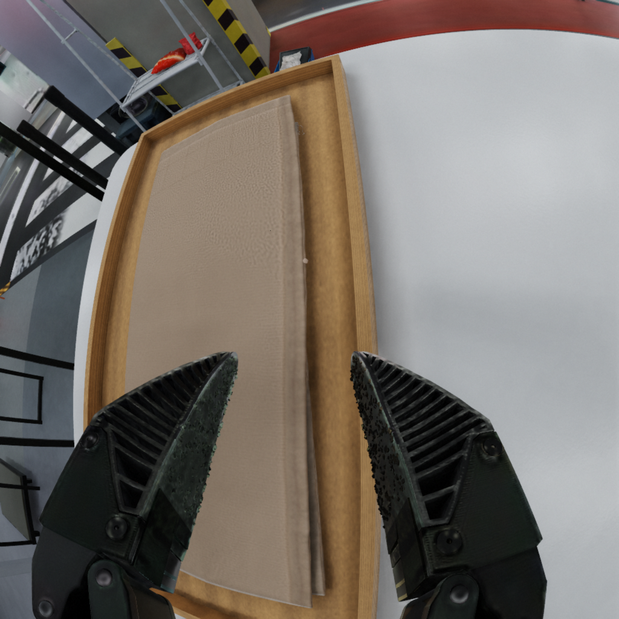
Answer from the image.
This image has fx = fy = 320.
### How far away from the viewer does the spot at pixel x=409, y=181 sit (centimetres)? Digits only.
21.1

### Compare the depth of the wooden tray wall near x=367, y=327 and the rack near x=141, y=85. Which is farther?
rack

### Tell me the distance between the camera and the spot at pixel x=188, y=317. Measure in centimetres. Digits only.
22.0

### Between the spot at pixel x=326, y=483 and the spot at pixel x=255, y=318, which is nearer the lens?
spot at pixel x=326, y=483

### Please give distance of the wooden tray wall near x=367, y=327 from the rack near x=141, y=85. Measure in centimetres. Digits only.
194.3

### How far is the spot at pixel x=326, y=483 away from the spot at pixel x=409, y=181 (centimetres)? Digits only.
21.0

